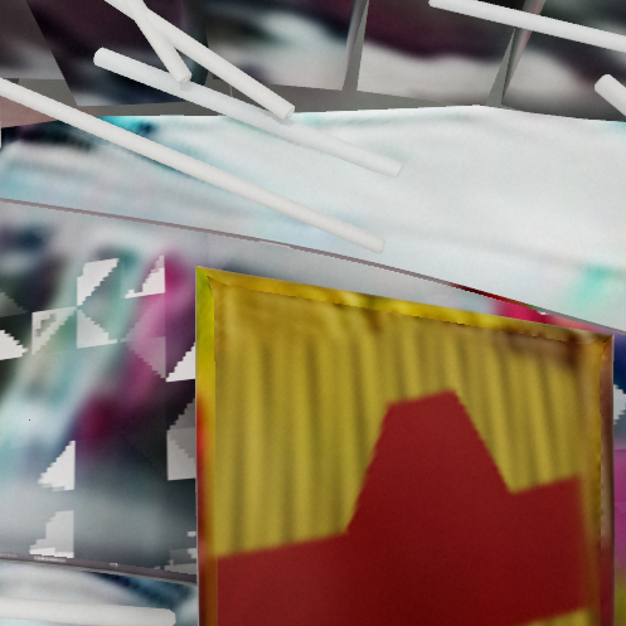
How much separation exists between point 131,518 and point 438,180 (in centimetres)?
7.4

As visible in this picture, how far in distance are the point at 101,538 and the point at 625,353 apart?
80 mm

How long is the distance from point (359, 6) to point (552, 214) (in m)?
0.07

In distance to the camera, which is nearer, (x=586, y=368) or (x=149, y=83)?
(x=586, y=368)

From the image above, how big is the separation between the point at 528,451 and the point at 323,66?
0.352 feet

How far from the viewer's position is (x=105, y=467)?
15.4 centimetres

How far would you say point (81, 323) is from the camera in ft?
0.54

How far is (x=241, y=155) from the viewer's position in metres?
0.18

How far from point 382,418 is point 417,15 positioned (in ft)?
0.30

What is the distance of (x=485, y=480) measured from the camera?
141 mm

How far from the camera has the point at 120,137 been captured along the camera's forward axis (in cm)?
17.6

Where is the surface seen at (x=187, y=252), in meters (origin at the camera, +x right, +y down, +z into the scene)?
(-0.020, -0.010, 0.168)

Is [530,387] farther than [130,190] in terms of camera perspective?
No

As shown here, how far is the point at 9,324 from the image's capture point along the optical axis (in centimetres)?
16.2

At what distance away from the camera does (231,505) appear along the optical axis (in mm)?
136

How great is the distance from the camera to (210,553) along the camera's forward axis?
0.14 meters

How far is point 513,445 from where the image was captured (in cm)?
14.3

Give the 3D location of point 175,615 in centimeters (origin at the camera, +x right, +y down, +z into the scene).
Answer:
(-2.1, 4.5, 15.8)

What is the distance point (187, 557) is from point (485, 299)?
0.188ft

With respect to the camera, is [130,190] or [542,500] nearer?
[542,500]

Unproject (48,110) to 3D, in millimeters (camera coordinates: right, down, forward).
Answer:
(-44, -34, 178)
